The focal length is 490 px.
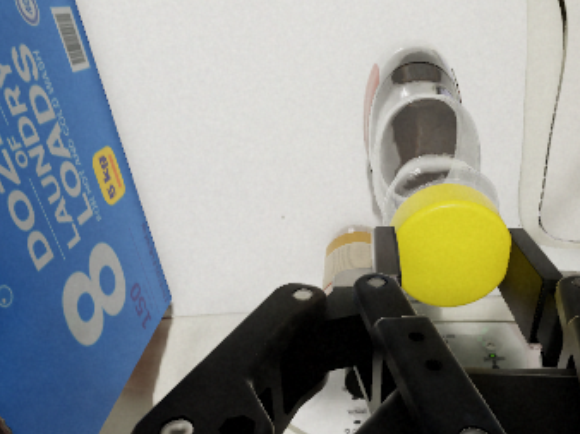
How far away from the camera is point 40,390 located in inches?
11.62

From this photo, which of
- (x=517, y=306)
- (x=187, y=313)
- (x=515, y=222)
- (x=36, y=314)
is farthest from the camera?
(x=187, y=313)

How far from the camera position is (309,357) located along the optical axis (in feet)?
0.39

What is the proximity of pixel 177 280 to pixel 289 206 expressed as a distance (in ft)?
0.46

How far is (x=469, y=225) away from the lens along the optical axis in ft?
0.49

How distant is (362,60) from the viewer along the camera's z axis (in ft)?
1.33

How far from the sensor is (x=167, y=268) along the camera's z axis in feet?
1.62

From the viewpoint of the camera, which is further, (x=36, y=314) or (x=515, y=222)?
(x=515, y=222)

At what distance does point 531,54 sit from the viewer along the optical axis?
0.39 m

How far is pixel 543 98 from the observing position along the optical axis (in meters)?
0.39

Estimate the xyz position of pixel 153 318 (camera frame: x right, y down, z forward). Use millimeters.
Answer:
(-123, 98, 458)

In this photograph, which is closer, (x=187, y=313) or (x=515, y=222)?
(x=515, y=222)

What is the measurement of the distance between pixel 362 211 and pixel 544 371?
364 millimetres

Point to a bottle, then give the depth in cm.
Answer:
[445,146], 20.6 cm

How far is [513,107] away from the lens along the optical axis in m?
0.41

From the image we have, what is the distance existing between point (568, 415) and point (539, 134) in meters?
0.38

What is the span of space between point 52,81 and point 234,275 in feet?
0.73

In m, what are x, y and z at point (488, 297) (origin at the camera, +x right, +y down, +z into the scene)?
(0.201, 0.084, 0.471)
